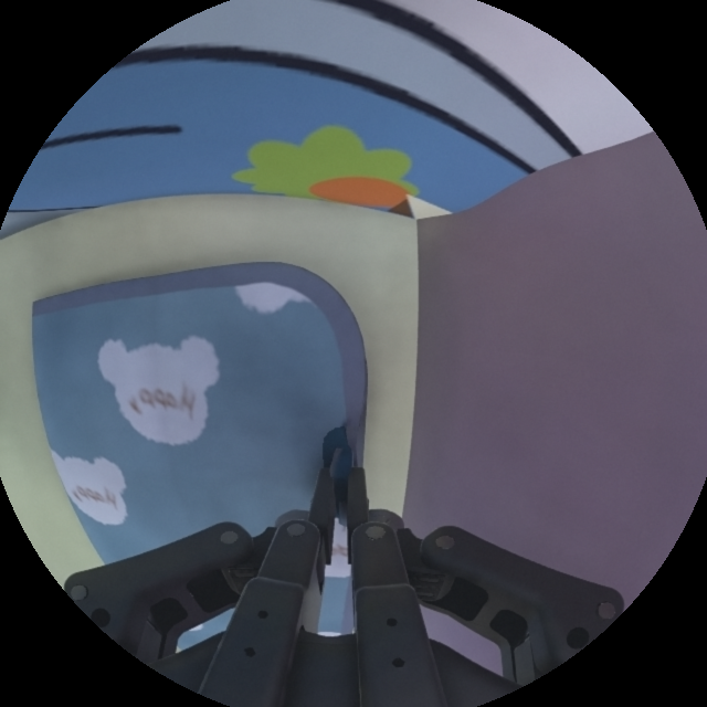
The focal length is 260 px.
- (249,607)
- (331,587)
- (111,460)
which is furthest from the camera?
(331,587)

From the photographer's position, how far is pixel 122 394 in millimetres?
91

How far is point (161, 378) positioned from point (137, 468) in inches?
2.28

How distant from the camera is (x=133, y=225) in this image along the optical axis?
0.093m

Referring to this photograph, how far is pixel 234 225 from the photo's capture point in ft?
0.380

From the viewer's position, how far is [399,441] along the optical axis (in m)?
0.165

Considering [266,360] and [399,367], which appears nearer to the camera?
[266,360]

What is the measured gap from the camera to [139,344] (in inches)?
3.67

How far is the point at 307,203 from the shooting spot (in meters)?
0.128

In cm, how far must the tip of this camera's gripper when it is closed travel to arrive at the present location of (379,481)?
7.1

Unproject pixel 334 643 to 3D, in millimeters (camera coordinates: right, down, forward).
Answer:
(-4, 55, 26)

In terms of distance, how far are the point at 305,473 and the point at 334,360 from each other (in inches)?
2.05

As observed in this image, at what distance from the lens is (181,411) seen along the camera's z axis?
9.9 centimetres

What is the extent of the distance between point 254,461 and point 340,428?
0.042 meters

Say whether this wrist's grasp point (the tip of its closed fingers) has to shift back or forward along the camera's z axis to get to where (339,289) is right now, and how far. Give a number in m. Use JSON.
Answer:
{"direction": "forward", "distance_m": 0.038}

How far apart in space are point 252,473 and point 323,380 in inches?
2.20

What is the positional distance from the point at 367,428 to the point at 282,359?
0.081 m

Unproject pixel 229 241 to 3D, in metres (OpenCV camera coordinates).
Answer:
(-0.065, -0.059, 0.116)

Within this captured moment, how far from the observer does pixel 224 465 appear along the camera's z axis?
0.334ft

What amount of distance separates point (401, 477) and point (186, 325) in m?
0.166

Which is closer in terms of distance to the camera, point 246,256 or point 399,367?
point 246,256

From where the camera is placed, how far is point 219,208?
4.38 inches

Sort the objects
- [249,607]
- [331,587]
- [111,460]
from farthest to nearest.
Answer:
[331,587] → [111,460] → [249,607]

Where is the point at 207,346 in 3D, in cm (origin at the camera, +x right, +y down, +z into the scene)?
(-6.1, -0.3, 9.6)

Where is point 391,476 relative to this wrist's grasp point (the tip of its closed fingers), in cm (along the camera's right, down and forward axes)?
(3.2, 2.9, 6.3)

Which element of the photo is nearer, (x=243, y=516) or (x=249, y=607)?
(x=249, y=607)

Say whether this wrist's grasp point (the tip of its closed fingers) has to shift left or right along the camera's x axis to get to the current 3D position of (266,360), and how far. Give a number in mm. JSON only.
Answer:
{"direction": "left", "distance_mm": 29}
